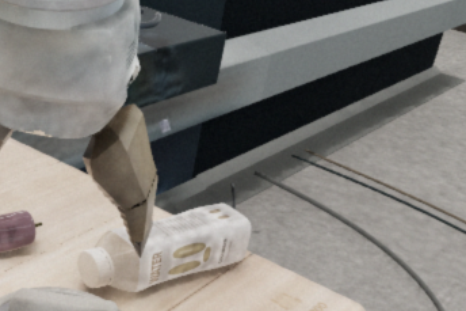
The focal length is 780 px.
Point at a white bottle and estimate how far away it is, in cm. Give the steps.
Pixel: (212, 242)
Opposite edges: (167, 217), (184, 275)
Size in the image = sqrt((184 - 167)^2 + (275 - 217)^2) = 60 px
True size ≈ 6.4 cm
Distance from the camera = focal length * true size / size in the image = 780 * 6.4 / 60 = 83.2 cm
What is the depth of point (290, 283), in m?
0.86
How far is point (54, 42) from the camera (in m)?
0.40
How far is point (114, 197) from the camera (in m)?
0.47
